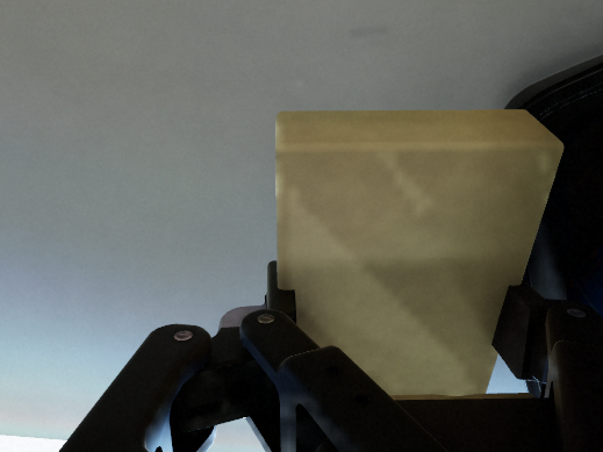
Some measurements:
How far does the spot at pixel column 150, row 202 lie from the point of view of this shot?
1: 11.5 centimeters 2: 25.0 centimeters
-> 2
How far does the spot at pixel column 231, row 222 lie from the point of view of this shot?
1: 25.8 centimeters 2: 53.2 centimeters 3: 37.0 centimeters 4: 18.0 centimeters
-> 1
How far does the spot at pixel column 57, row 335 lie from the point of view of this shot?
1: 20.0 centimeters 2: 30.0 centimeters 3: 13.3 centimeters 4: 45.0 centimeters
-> 2
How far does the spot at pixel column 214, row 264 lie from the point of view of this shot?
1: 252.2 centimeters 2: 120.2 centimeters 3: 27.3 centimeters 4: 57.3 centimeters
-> 3
